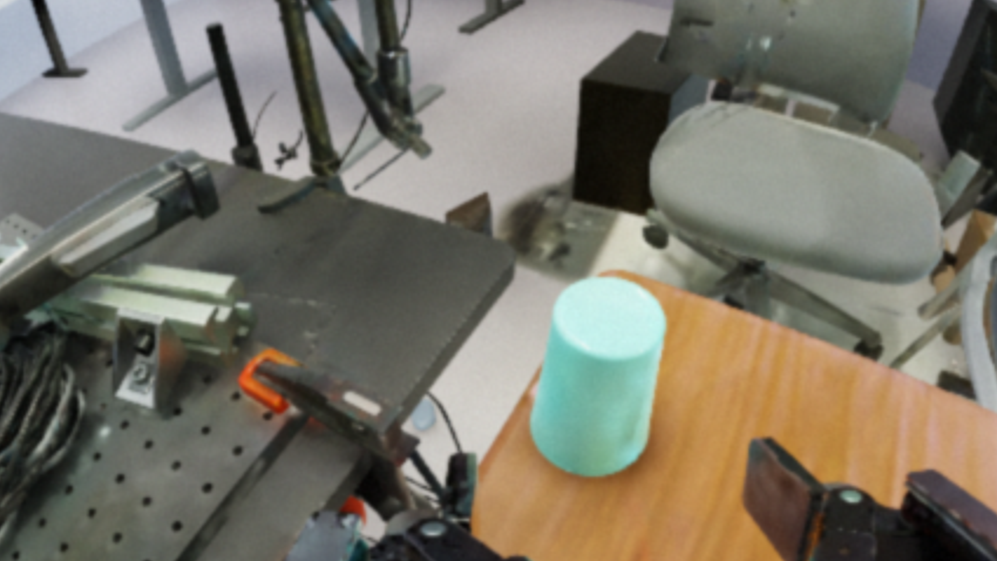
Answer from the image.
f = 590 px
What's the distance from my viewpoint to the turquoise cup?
Somewhere near 18.5 centimetres.
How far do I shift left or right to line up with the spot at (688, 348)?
I'd say 5.8 centimetres right.
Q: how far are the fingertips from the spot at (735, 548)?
approx 8.2 centimetres
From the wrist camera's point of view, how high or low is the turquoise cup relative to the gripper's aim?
Go 2.0 centimetres up.
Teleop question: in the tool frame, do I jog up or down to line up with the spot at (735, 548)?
The gripper should go down.
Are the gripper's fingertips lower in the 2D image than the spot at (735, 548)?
No.
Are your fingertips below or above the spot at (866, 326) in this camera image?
The fingertips appear below the spot at (866, 326) in the camera image.
